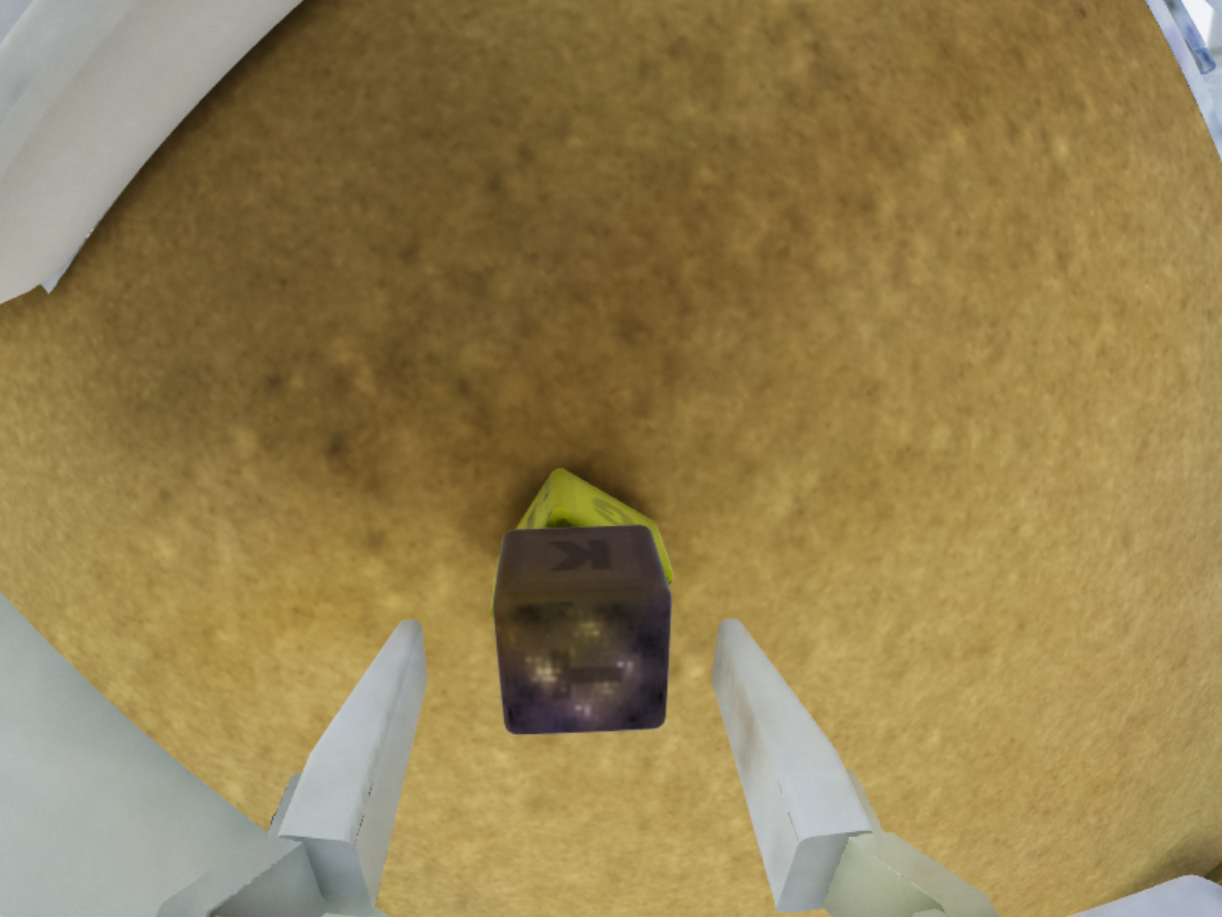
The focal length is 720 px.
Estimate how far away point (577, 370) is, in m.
0.197
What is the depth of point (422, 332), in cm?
19.3
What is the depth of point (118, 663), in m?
0.236
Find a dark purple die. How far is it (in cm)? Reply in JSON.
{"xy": [571, 647], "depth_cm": 14.6}
